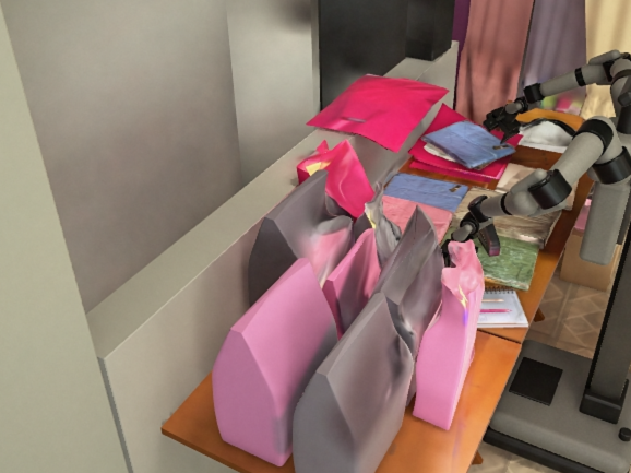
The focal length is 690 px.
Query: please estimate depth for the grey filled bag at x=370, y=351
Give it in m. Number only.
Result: 1.43
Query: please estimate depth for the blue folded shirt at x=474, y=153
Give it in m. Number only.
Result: 2.73
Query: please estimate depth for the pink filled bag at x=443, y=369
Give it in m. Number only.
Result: 1.59
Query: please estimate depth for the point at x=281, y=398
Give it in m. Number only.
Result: 1.47
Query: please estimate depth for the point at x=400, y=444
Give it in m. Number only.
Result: 1.63
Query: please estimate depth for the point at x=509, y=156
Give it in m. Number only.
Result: 2.79
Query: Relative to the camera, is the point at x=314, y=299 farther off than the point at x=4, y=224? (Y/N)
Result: Y.
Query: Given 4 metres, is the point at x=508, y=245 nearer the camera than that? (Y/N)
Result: Y.
